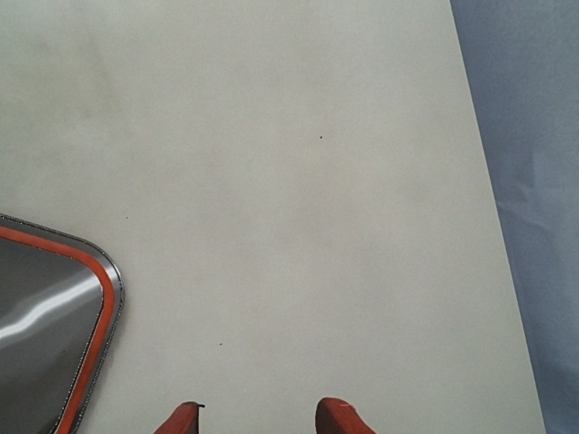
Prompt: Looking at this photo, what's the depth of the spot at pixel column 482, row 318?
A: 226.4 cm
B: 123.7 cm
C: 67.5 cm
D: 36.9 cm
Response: D

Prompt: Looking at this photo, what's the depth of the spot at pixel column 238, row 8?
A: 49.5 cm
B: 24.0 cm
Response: B

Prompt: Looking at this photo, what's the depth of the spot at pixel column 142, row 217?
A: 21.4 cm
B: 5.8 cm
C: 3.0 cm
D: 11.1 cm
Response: A

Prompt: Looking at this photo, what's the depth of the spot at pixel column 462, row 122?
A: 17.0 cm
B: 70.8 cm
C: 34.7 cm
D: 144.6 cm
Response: C

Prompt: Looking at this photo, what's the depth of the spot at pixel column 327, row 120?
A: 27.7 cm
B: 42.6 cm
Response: A

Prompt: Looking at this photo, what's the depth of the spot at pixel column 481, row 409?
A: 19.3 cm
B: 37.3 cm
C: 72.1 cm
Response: B

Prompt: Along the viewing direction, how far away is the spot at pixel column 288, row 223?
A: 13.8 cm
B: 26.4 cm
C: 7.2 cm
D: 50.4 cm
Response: B

